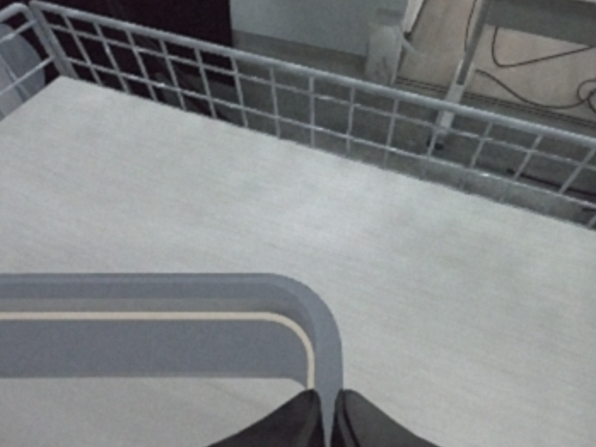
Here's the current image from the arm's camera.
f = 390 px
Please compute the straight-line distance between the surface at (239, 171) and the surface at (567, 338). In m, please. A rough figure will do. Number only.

0.20

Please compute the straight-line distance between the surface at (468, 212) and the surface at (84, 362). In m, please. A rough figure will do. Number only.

0.20

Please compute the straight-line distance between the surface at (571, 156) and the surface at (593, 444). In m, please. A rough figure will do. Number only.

1.45

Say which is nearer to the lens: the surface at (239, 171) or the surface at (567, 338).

surface at (567, 338)

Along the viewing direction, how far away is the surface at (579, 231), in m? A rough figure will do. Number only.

0.20

